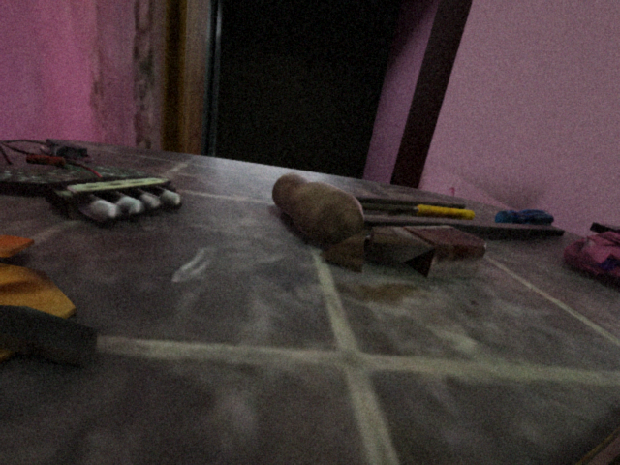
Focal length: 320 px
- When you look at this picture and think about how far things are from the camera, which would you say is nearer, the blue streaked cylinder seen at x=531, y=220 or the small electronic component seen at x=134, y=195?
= small electronic component
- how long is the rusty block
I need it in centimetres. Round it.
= 7
